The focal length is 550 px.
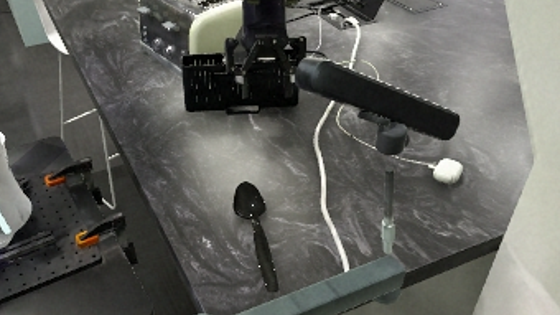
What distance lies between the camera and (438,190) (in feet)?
3.371

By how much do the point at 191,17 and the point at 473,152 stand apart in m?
0.662

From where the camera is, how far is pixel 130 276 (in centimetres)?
94.2

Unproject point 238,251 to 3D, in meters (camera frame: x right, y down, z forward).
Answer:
(-0.069, 0.152, 0.882)

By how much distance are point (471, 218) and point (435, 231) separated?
0.076m

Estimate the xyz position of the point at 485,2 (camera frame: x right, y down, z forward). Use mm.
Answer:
(614, -467, 1763)

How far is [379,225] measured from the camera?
0.947 meters

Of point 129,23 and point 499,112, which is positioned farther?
point 129,23

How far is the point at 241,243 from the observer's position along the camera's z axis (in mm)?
897

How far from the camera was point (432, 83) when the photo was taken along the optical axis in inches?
53.08

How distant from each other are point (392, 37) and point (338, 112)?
439mm

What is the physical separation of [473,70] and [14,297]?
114.8 centimetres

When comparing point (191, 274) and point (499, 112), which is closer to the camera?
point (191, 274)

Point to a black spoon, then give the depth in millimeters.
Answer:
(252, 203), 964 millimeters

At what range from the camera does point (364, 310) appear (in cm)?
148.0

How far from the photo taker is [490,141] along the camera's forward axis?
1160mm

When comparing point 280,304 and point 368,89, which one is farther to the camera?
point 280,304

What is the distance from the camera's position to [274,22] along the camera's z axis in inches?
36.49
